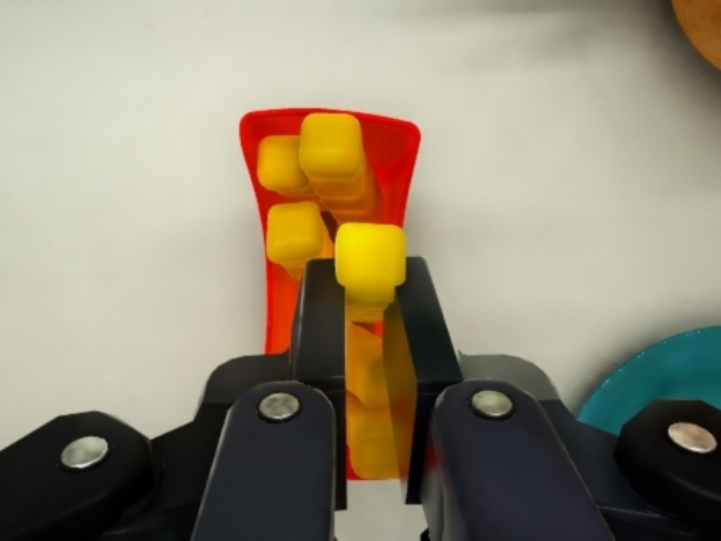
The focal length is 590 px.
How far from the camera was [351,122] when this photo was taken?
111mm

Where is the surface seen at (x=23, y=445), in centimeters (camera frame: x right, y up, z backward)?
(-3.3, -1.7, -5.6)

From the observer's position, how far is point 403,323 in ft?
0.269

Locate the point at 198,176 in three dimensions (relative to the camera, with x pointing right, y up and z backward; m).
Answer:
(-0.051, 0.030, -0.185)

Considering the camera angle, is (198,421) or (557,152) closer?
(198,421)

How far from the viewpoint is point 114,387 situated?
0.189 m

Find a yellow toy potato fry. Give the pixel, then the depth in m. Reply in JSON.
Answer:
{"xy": [372, 264], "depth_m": 0.092}

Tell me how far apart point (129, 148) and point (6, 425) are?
100 millimetres

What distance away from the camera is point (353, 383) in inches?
5.02

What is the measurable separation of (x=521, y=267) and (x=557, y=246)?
13 mm

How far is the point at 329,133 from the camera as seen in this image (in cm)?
11.0

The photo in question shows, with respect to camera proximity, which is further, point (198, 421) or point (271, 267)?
point (271, 267)

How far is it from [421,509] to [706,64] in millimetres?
166

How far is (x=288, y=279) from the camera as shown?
157 mm

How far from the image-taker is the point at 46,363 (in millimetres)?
188

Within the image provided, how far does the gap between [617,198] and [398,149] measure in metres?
0.091

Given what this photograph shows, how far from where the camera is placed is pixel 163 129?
18.3 centimetres

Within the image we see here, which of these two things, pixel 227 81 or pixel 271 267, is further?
pixel 227 81
